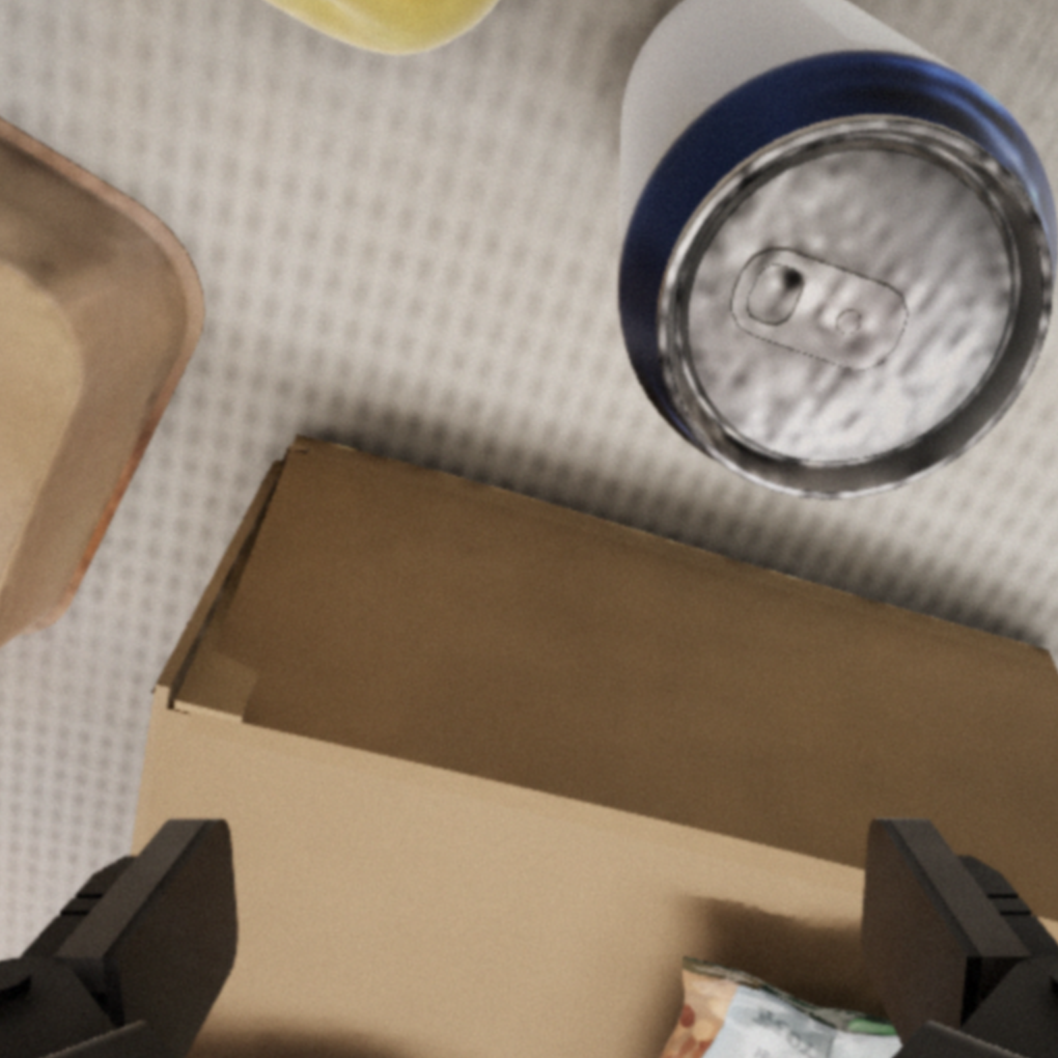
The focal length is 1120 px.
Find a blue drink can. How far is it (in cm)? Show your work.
Location: (909, 254)
Edges: (618, 235), (1057, 235)
Size in pixels = 1057 − 618 = 439 px
True size ≈ 6.0 cm
Depth = focal length × true size ÷ size in pixels = 1120 × 6.0 ÷ 439 = 15.3 cm
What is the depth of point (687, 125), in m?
0.158
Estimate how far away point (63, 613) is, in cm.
38.0
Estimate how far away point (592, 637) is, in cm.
30.0
